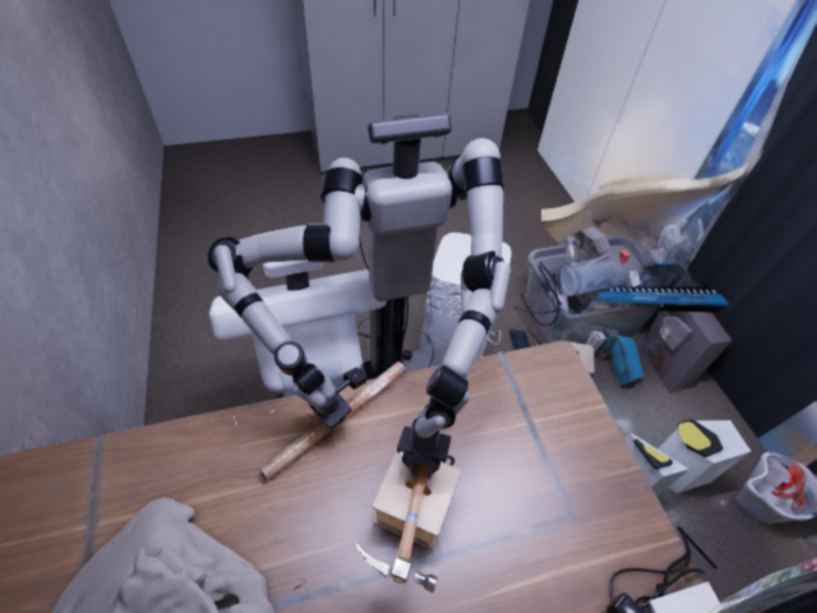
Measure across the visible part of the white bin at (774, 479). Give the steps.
Actual span: about 26.7 cm
Edges: (768, 523), (799, 462)
Span in pixels = sqrt((799 - 768)^2 + (523 - 462)^2) = 68 px
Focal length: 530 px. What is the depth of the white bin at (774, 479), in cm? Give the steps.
Distance from the camera = focal length * actual span / span in pixels = 530 * 26.7 / 68 = 208.1 cm
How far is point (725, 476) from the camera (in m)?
2.194
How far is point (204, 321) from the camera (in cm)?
258.9
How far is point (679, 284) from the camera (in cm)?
241.9
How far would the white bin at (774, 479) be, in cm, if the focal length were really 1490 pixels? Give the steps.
Distance from the camera = focal length * actual span / span in pixels = 1490 * 26.7 / 68 = 585.0 cm
